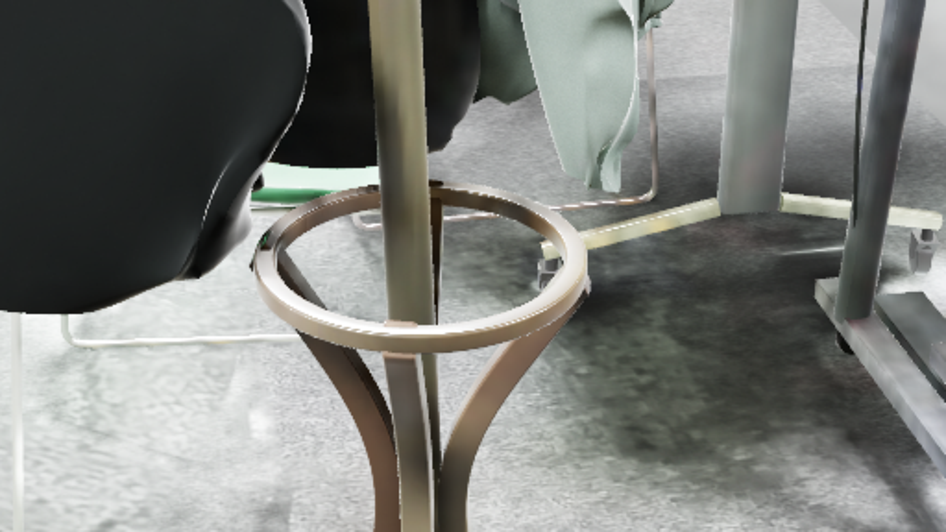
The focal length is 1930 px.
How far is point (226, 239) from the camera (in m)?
1.53
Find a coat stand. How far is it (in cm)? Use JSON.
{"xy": [425, 495], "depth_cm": 165.9}
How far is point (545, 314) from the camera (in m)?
1.52
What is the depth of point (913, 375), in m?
2.32
